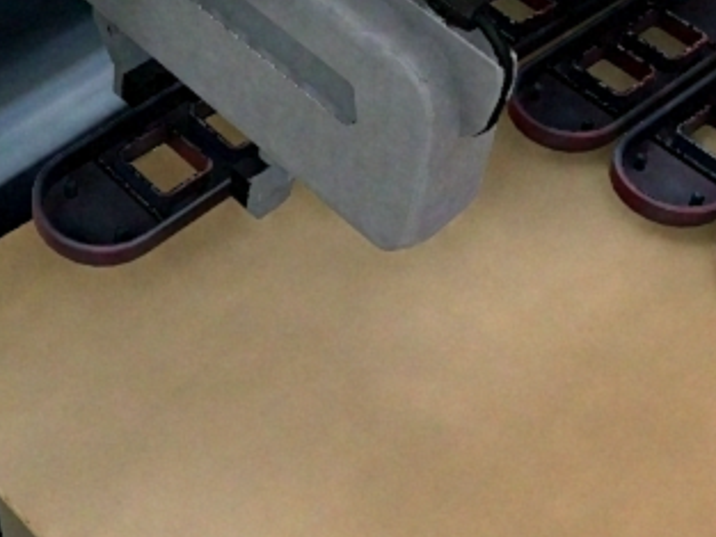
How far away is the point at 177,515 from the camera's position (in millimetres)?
412

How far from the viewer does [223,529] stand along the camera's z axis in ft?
1.347

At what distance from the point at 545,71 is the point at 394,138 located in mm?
210

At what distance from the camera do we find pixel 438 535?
0.418 meters

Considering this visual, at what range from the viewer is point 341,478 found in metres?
0.427

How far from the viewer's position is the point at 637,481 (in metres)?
0.438

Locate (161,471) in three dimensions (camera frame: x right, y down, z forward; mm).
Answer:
(-63, 65, 421)

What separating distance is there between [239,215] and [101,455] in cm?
11.3

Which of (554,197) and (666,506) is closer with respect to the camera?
(666,506)

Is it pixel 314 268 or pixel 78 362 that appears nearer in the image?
pixel 78 362

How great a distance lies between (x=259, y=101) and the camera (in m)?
0.399

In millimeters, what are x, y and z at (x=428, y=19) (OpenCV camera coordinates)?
(19, -66, 350)

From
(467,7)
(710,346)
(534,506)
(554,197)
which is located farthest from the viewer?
(554,197)

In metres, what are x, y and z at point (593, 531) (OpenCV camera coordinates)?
(0.072, 0.081, 0.425)

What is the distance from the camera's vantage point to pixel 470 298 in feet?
1.571

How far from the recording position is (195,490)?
418mm

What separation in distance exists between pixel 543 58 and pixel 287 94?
19.1 centimetres

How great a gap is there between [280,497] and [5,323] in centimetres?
11.5

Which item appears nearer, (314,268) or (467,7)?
(467,7)

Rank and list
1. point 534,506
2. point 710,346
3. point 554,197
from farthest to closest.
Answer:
point 554,197 > point 710,346 > point 534,506

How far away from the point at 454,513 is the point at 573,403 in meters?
0.061

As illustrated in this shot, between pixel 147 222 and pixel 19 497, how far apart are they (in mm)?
103

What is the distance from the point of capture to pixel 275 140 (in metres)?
0.404
